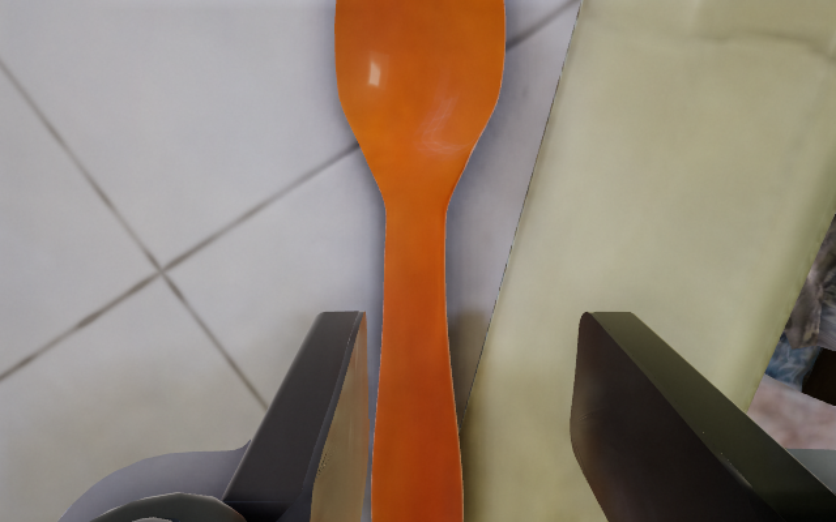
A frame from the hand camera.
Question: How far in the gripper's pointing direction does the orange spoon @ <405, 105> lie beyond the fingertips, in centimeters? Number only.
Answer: 4.1

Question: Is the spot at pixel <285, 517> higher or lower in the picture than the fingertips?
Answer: lower

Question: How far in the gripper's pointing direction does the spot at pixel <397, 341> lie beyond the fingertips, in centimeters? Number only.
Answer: 3.2

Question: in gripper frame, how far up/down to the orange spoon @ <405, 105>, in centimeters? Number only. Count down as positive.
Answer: -3.8

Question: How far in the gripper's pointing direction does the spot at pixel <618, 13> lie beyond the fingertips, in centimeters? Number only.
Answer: 4.2

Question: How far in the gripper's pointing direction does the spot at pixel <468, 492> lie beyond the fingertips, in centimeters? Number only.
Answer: 4.0

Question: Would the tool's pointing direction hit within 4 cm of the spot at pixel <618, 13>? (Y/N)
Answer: N

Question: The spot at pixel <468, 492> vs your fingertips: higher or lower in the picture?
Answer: lower

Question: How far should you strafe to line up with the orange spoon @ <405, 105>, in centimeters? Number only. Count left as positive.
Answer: +1.0

